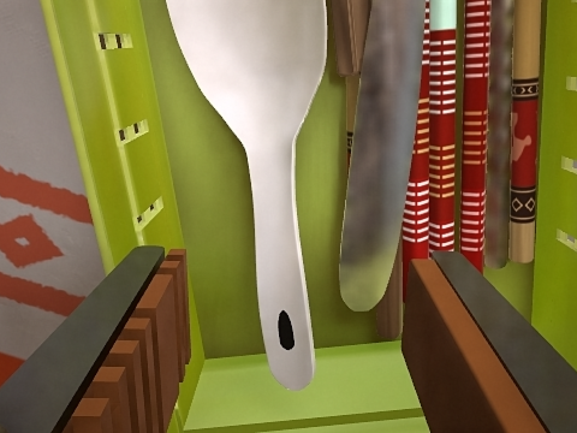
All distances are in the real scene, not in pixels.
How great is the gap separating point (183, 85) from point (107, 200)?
4.4 cm

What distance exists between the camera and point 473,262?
0.15m

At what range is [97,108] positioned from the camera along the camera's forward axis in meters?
0.11

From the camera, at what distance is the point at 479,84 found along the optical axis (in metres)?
0.13

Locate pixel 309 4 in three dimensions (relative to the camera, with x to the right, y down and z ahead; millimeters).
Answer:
(5, -48, 119)

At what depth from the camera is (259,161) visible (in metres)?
0.13

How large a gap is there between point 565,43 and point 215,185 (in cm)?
9.7

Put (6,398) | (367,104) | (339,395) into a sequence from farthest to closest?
(339,395) → (367,104) → (6,398)

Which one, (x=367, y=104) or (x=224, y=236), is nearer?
(x=367, y=104)

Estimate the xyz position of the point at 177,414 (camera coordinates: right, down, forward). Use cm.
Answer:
(-2.9, 5.2, 13.8)

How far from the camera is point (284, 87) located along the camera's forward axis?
0.13 m

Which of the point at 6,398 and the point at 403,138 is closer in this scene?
the point at 6,398

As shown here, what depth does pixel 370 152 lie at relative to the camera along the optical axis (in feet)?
0.42

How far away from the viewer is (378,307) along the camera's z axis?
153 mm

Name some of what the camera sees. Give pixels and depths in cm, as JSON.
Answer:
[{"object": "large steel spoon", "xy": [388, 175], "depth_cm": 13.1}, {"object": "tan decorated chopstick", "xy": [530, 39], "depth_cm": 12.8}, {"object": "brown wooden chopstick", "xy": [394, 303], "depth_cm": 15.0}, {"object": "white spoon", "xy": [259, 39], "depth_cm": 13.3}, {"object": "steel chopstick", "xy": [498, 189], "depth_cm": 14.1}]

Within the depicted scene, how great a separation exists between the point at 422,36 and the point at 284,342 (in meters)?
0.08

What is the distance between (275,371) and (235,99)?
0.229 ft

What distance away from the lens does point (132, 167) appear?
0.12m
